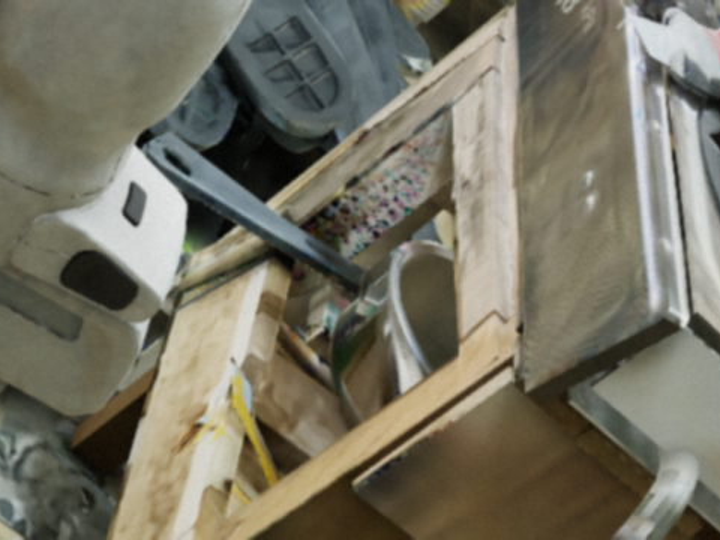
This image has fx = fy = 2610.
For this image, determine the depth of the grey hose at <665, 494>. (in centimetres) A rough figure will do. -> 112 cm.
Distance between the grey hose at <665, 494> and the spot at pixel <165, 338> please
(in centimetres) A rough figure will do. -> 41 cm.
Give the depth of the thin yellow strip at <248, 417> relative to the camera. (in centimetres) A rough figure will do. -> 134 cm.
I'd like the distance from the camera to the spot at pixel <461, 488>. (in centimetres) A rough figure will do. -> 122 cm.
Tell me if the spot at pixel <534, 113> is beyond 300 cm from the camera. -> Nope.
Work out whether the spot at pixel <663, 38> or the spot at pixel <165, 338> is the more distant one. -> The spot at pixel <165, 338>.
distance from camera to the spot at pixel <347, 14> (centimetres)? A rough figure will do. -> 168 cm.
